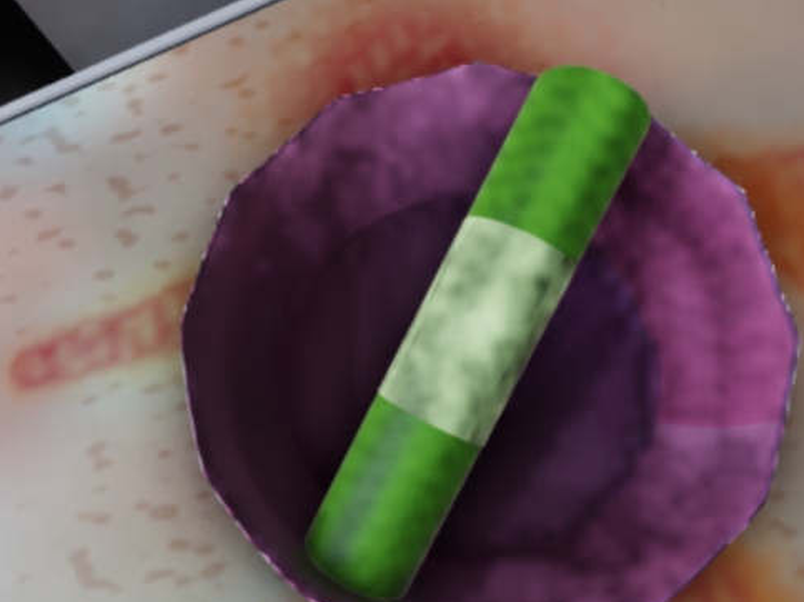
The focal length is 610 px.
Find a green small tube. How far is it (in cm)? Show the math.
Position in the image: (493, 316)
Edges: (345, 586), (607, 75)
Span in the image = √((607 − 345)² + (586 − 75)²) = 574 px
Actual span ≈ 6.5 cm
Distance from the camera = focal length × actual span ÷ span in the image = 610 × 6.5 ÷ 574 = 6.9 cm
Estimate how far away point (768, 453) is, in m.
0.067
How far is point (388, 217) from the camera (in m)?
0.097
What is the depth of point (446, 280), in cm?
7.2
